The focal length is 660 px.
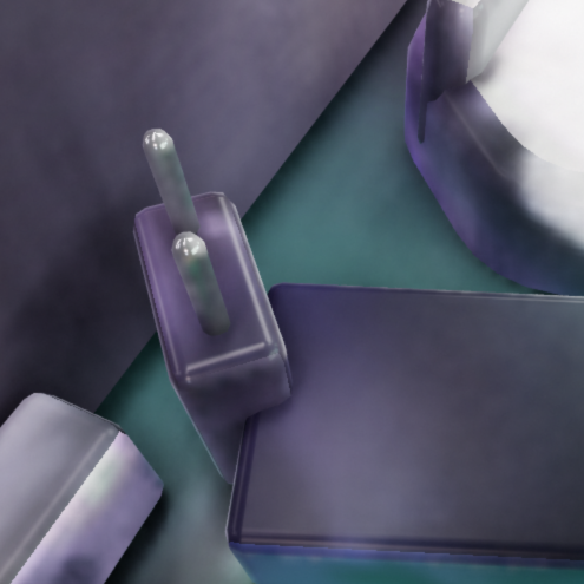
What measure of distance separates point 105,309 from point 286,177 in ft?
0.205

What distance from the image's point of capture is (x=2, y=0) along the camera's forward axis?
0.088m

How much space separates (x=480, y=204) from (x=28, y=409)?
0.298 feet

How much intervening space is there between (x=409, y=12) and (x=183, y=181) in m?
0.137

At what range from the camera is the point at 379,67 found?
189 mm

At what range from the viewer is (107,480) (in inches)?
3.88

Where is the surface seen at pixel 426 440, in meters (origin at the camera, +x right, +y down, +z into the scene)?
(0.019, 0.022, 0.091)

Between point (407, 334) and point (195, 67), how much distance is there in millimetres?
60

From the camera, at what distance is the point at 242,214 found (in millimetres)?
153

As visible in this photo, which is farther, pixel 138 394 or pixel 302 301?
pixel 138 394

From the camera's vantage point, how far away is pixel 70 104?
0.333 feet

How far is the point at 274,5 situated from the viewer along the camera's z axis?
139mm

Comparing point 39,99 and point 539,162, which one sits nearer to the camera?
point 39,99

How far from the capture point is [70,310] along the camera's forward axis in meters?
0.113

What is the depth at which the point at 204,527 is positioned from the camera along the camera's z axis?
0.114m

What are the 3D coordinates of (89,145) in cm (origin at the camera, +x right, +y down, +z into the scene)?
(-2.9, -2.1, 10.7)

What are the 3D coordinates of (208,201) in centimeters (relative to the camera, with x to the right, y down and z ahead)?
(-1.2, -1.3, 10.6)

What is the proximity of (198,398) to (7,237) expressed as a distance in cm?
3.4

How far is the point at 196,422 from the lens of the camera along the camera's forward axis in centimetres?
9.6

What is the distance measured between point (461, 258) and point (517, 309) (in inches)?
1.70
